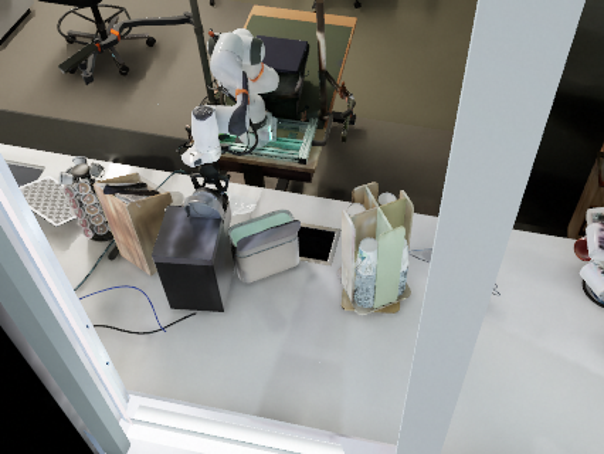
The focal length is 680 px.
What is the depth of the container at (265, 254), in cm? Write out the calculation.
Actual size ≈ 24.8 cm
Edge pixels: (232, 256), (297, 234)
Apparent size = √((297 - 232)² + (256 - 234)²) = 69 px
Distance from the camera = focal length × actual size / apparent size = 680 × 24.8 / 69 = 244.4 cm
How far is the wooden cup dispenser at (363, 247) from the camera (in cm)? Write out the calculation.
Actual size ≈ 21.8 cm
Edge pixels: (341, 247), (402, 249)
Apparent size = √((402 - 341)² + (249 - 247)²) = 61 px
Distance from the camera = focal length × actual size / apparent size = 680 × 21.8 / 61 = 243.0 cm
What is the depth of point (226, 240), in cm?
244.0
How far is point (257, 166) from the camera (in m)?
3.175
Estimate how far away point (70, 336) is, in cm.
170.7
